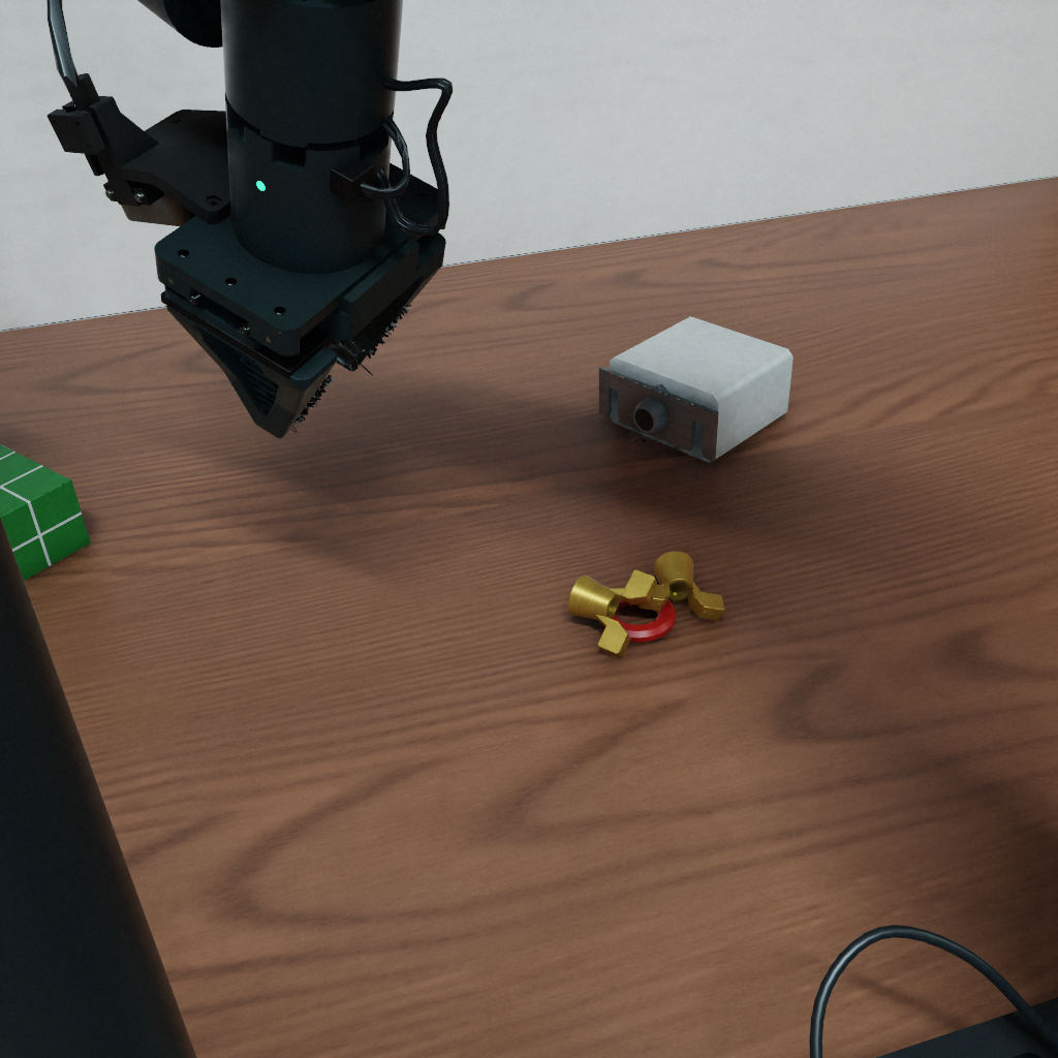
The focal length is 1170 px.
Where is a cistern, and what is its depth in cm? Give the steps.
Pixel: (701, 409)
Edge pixels: (610, 359), (779, 416)
Apparent span = √((779 − 610)² + (416 − 359)²) = 178 px
Actual span ≈ 11.1 cm
Depth = focal length × actual span / apparent span = 1170 × 11.1 / 178 = 73.0 cm
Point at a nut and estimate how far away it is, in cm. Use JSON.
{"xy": [597, 594], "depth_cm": 55.6}
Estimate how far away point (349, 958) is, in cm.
42.4
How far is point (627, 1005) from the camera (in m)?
0.40
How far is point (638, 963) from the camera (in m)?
0.42
